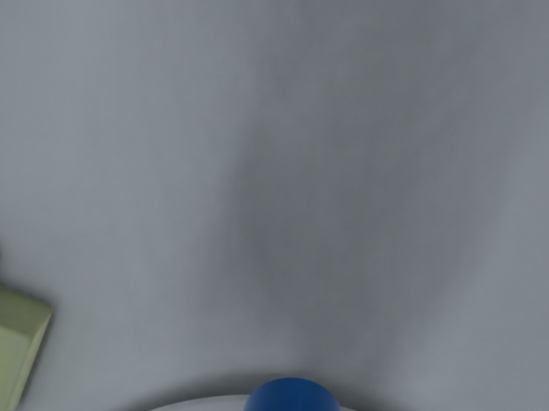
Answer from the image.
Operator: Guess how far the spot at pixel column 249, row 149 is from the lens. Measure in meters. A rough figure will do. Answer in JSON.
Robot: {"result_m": 0.23}
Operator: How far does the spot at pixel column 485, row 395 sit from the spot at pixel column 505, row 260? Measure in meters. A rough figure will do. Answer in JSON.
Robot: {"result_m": 0.05}
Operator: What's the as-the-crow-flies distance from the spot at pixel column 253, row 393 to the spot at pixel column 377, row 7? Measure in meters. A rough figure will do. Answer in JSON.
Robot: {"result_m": 0.10}
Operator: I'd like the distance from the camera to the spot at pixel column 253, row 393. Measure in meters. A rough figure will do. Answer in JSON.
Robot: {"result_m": 0.20}
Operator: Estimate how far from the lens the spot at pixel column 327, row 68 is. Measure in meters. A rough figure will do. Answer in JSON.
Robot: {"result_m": 0.22}
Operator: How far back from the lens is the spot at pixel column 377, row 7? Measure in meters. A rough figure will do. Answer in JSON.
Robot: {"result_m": 0.21}
